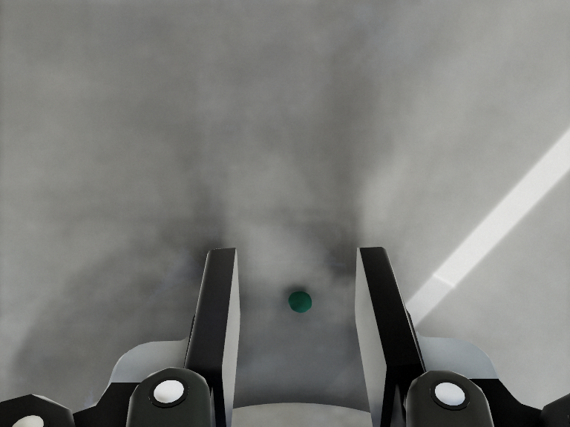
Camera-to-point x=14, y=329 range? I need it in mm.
143
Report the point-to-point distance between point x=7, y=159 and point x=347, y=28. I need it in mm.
78
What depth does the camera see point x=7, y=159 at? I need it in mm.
118
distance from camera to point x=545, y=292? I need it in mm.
137
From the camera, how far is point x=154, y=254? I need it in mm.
131
